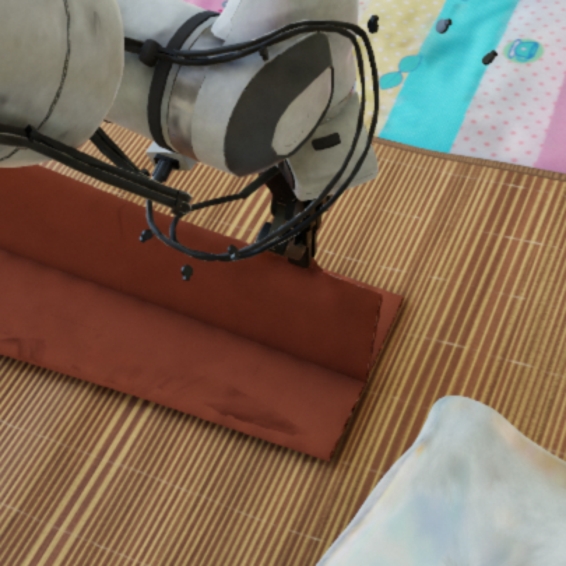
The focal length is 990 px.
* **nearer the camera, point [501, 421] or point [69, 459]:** Point [501, 421].
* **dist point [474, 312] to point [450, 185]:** 196mm.
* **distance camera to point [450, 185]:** 1187mm.
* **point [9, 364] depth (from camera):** 1039mm.
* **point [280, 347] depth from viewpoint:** 1010mm.
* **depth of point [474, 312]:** 1057mm.
